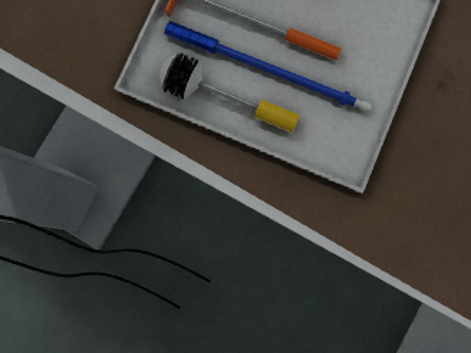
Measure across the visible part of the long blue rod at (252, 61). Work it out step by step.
True size ≈ 23.9 cm
Endpoints: (166, 27), (370, 108)
Size in pixels = √((370 - 166)² + (108 - 27)²) = 219 px
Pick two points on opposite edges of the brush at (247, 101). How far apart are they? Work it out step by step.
True size ≈ 15.5 cm
Endpoints: (160, 67), (297, 122)
Size in pixels = √((297 - 160)² + (122 - 67)²) = 148 px
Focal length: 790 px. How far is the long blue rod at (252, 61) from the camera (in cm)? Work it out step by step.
Depth = focal length × true size / size in pixels = 790 × 23.9 / 219 = 86.2 cm
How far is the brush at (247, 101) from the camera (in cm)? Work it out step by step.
Depth = focal length × true size / size in pixels = 790 × 15.5 / 148 = 82.7 cm
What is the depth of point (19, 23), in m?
0.912
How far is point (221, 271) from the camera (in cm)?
155.5
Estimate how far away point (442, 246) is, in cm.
80.2
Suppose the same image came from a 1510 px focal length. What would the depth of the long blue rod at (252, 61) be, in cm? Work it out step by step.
Depth = focal length × true size / size in pixels = 1510 × 23.9 / 219 = 164.8 cm
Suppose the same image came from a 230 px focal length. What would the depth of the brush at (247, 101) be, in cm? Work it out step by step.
Depth = focal length × true size / size in pixels = 230 × 15.5 / 148 = 24.1 cm
